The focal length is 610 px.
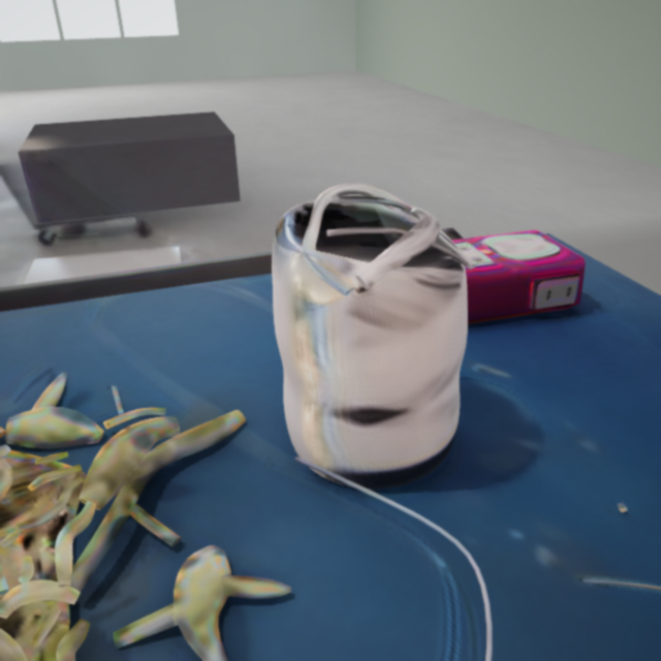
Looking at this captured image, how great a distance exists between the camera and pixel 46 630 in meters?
0.16

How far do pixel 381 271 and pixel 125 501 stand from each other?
120 mm

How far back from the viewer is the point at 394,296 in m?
0.19

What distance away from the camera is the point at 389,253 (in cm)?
19.5

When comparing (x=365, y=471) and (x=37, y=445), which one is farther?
(x=37, y=445)

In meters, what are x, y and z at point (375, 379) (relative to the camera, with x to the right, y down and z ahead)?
(0.015, 0.017, 0.206)

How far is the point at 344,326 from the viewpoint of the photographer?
199 millimetres

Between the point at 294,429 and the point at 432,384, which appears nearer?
the point at 432,384

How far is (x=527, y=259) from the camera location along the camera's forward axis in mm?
341

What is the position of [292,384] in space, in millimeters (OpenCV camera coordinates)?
(-14, 20, 227)

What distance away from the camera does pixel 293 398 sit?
230mm

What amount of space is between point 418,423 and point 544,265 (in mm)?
162

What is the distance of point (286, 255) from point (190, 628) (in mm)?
119

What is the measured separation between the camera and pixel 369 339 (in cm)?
19.9

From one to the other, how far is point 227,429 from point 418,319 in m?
0.10

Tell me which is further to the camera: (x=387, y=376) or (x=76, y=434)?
(x=76, y=434)

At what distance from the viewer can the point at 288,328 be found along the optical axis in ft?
0.70
